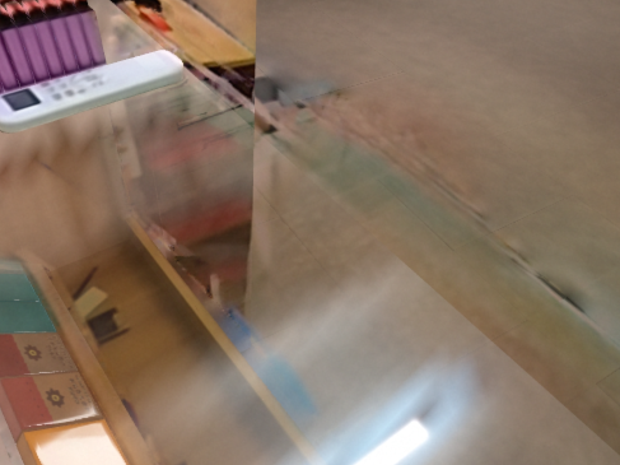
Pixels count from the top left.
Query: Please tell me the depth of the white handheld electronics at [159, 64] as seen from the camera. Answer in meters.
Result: 0.462 meters
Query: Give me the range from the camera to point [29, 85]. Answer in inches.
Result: 17.2 inches
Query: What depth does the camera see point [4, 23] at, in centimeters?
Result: 40.8 centimeters
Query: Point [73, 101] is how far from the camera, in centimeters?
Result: 42.4 centimeters
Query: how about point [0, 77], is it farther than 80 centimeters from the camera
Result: no
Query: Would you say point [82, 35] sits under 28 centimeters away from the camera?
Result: no
